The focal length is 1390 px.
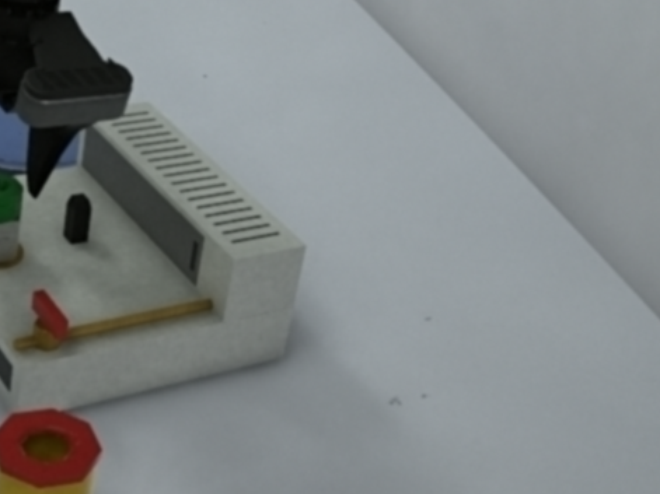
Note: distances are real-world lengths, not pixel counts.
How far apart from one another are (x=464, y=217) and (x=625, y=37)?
0.208 m

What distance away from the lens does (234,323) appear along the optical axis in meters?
0.973

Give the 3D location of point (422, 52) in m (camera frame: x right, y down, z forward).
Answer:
(0.101, -0.215, 1.549)

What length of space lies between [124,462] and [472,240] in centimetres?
45.0

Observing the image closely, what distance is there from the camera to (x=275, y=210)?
1.211 m

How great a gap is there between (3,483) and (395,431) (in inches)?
12.96

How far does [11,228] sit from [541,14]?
1.957 ft

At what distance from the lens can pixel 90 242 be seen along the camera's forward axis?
1.020 meters

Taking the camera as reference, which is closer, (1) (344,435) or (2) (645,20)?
(1) (344,435)

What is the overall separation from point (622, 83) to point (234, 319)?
443 millimetres

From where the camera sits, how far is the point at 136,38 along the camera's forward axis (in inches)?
58.10

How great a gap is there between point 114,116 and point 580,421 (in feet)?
1.339

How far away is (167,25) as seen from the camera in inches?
59.88

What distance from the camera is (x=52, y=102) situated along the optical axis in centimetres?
83.8

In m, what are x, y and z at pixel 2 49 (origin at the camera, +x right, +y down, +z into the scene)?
(-0.209, -0.126, 0.871)

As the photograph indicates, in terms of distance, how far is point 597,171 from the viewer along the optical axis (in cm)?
125.6

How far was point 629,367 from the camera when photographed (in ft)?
3.632

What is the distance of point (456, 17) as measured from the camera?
58.20 inches

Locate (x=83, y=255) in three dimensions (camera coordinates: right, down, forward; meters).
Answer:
(-0.179, 0.006, 1.004)
